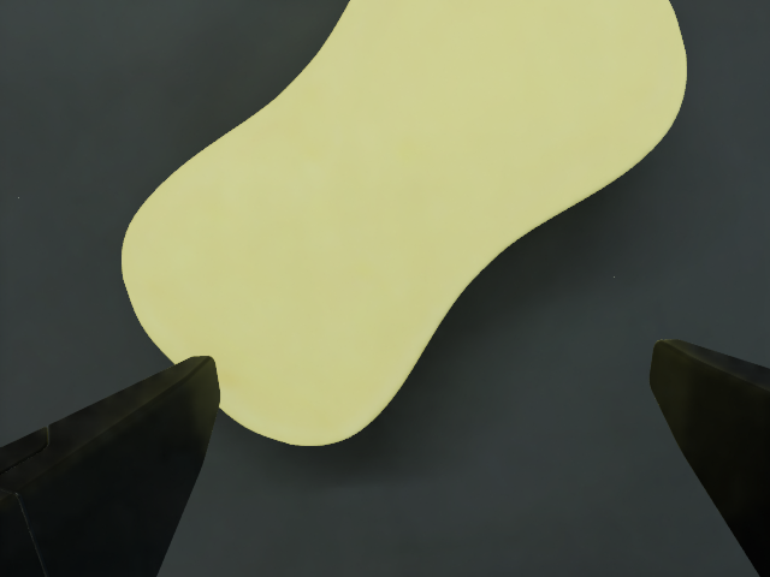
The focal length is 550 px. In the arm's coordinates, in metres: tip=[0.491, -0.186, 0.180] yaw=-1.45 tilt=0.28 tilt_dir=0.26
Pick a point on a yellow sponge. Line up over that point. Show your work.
Yellow sponge: at (296, 271)
Where the gripper would land: (424, 312)
Error right in the image ~ -0.048 m
Error up in the image ~ 0.018 m
Image right, in the arm's axes = (cos(yaw), sin(yaw)) = (cos(-1.45), sin(-1.45)) = (0.121, -0.993)
Image up, in the arm's axes = (-sin(yaw), cos(yaw)) = (0.993, 0.121)
Move = error right * image right + error up * image up = -0.048 * (0.121, -0.993) + 0.018 * (0.993, 0.121) = (0.012, 0.050) m
Target = tip + move = (0.491, -0.186) + (0.012, 0.050) = (0.503, -0.136) m
Length of the move = sqrt(0.012**2 + 0.050**2) = 0.051 m
Already lined up (within 0.02 m)? 0.051 >= 0.02, so no
